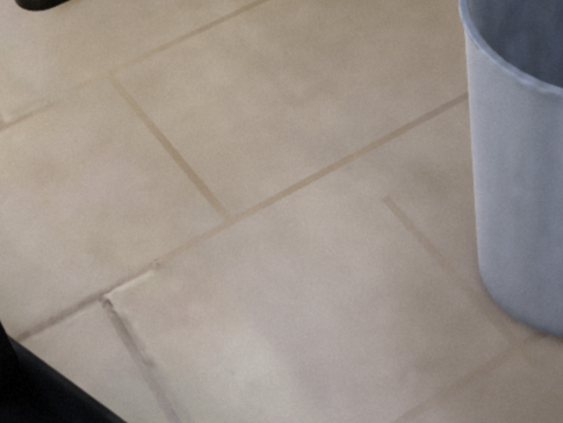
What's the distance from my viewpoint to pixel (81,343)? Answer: The depth is 42.8in.
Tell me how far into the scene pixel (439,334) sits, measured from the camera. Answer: Roughly 41.5in.
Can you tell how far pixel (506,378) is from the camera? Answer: Depth: 40.0in.
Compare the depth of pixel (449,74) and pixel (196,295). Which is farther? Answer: Probably pixel (449,74).
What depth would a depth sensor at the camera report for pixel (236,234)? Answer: 45.9in from the camera.
